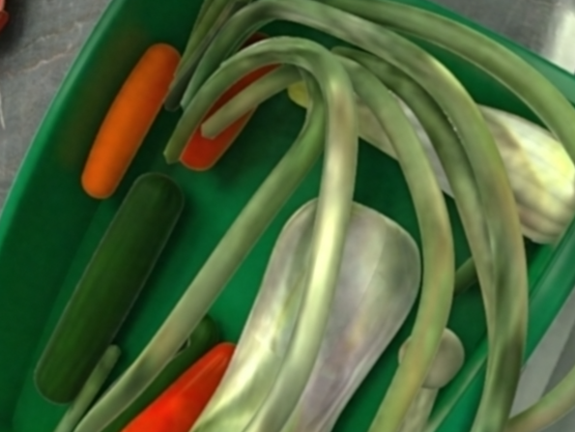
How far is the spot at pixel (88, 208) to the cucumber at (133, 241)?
approx 0.065m

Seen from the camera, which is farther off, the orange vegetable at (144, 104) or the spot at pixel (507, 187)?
It's the orange vegetable at (144, 104).

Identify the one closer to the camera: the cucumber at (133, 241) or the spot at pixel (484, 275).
The spot at pixel (484, 275) is closest.

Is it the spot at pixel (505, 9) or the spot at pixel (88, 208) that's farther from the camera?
the spot at pixel (88, 208)

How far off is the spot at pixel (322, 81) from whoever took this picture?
Around 0.145m.

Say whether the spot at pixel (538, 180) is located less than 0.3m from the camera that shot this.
Yes

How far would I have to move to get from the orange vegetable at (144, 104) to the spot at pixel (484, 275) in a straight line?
Estimated: 0.192m.

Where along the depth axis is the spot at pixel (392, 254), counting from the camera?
0.176m.

